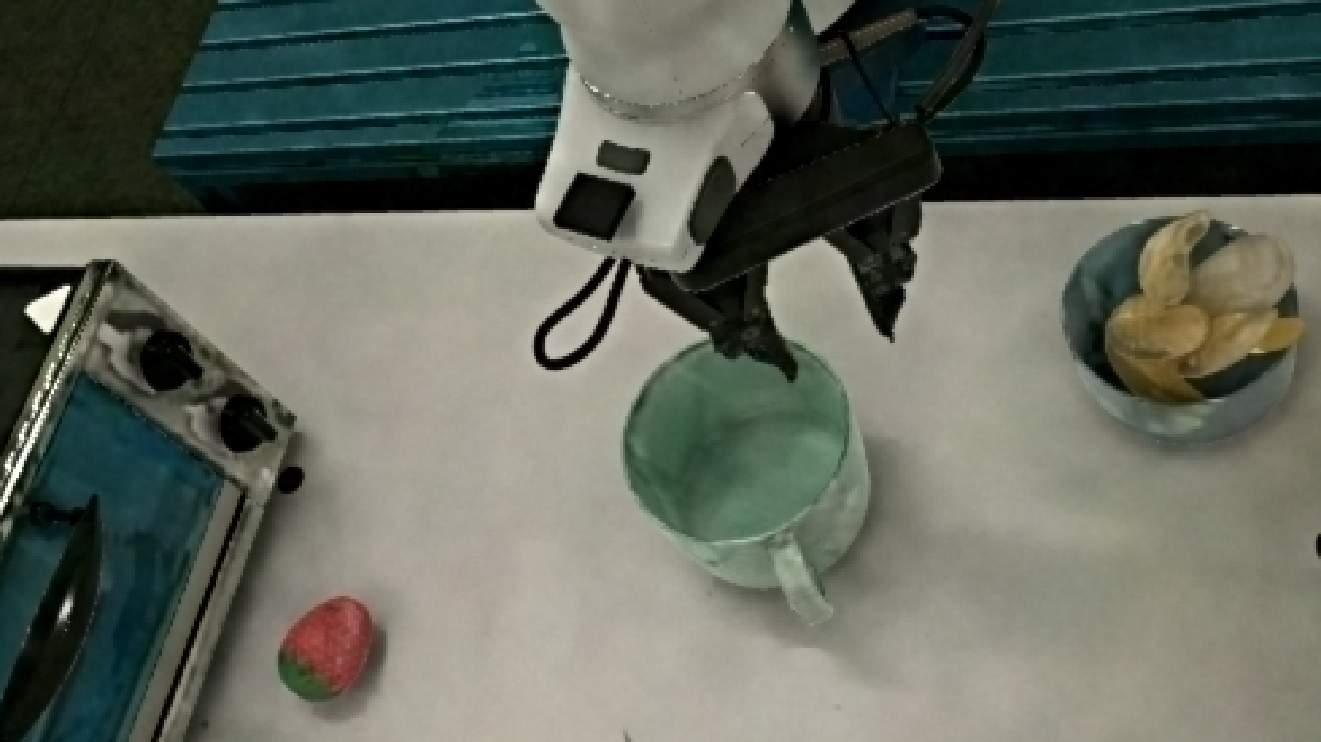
need width of the strawberry seen at (303, 659)
I need it in m.
=> 0.061 m
The black toaster oven seen at (60, 438) is how far from the strawberry seen at (303, 659), in m?
=> 0.187 m
